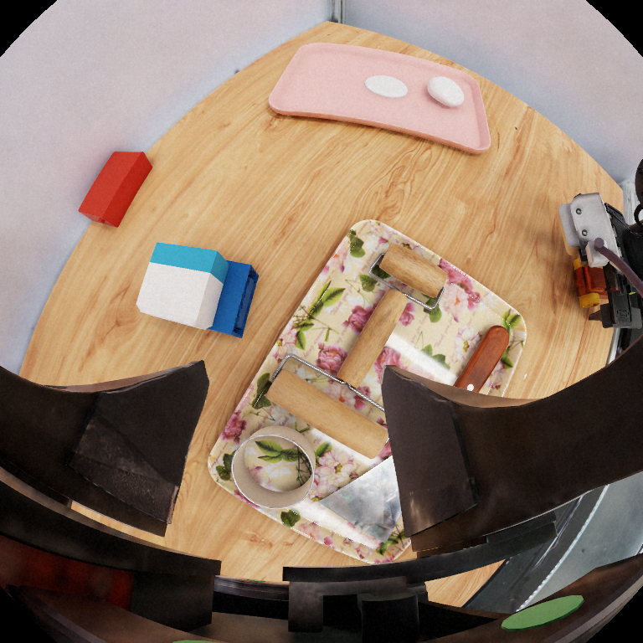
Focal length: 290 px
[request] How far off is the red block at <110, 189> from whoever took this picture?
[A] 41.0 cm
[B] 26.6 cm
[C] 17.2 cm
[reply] B
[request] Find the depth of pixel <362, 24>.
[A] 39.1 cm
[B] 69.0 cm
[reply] A
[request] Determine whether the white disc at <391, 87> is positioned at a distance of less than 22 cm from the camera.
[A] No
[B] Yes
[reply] A
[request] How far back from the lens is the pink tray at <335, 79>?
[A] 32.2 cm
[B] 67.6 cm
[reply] A
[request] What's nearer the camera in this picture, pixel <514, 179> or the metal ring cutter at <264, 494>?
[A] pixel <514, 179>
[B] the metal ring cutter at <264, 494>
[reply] B
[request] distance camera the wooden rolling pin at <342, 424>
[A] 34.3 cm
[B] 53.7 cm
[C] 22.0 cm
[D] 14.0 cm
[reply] C
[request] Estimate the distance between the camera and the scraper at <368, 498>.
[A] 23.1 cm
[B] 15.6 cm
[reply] A
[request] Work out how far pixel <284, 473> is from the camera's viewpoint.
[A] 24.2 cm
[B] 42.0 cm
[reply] A
